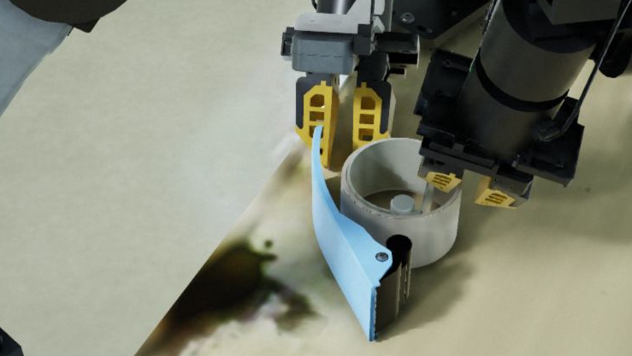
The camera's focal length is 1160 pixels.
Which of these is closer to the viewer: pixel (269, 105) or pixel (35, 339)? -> Pixel (35, 339)
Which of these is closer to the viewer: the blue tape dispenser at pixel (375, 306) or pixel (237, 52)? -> The blue tape dispenser at pixel (375, 306)
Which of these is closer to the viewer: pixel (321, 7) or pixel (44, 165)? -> Pixel (321, 7)
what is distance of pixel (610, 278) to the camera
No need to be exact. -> About 0.8 meters
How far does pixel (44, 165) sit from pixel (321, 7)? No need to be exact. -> About 1.2 meters
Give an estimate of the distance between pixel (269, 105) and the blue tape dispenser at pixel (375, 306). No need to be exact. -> About 1.4 meters
